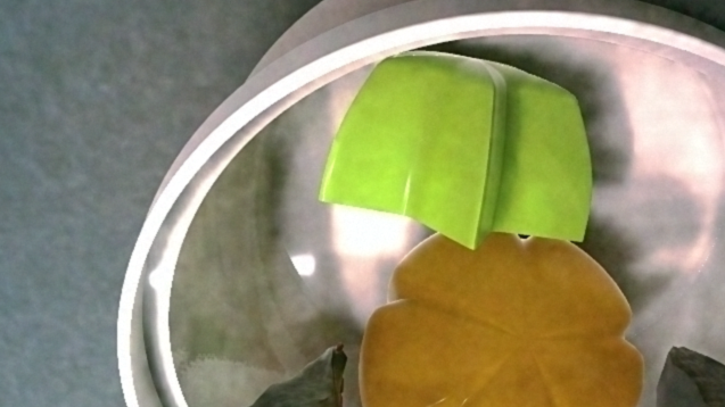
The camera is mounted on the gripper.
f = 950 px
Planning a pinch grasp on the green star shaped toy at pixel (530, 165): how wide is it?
Best guess: 4.2 centimetres.
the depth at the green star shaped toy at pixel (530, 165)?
15.4 centimetres.
